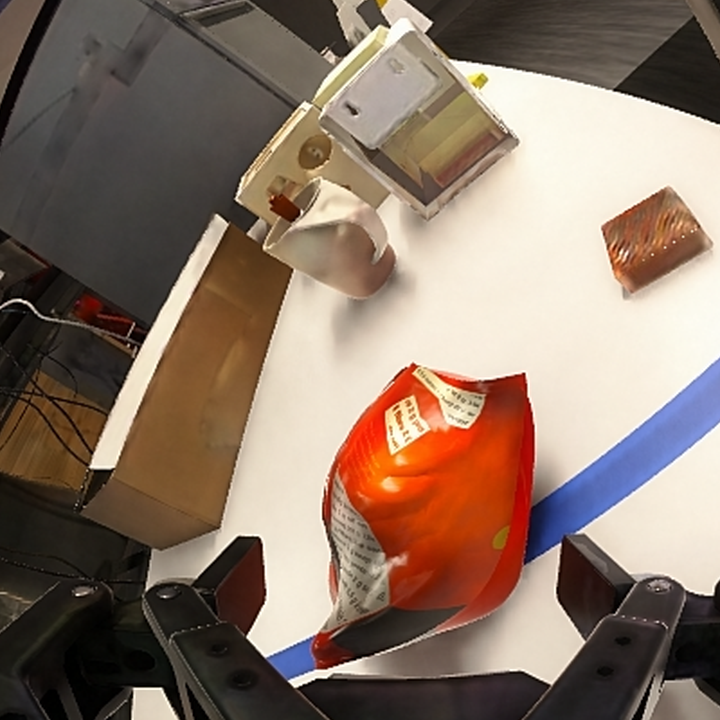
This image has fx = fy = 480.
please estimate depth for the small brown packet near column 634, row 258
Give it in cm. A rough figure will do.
roughly 20 cm
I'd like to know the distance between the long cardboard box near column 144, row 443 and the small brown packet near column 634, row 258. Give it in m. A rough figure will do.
roughly 0.44 m
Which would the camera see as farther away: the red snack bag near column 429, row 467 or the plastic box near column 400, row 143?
the plastic box
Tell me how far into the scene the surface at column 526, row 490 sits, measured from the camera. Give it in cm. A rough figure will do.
roughly 18 cm
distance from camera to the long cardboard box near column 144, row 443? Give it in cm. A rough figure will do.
roughly 44 cm
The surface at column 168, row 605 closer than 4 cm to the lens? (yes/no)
no
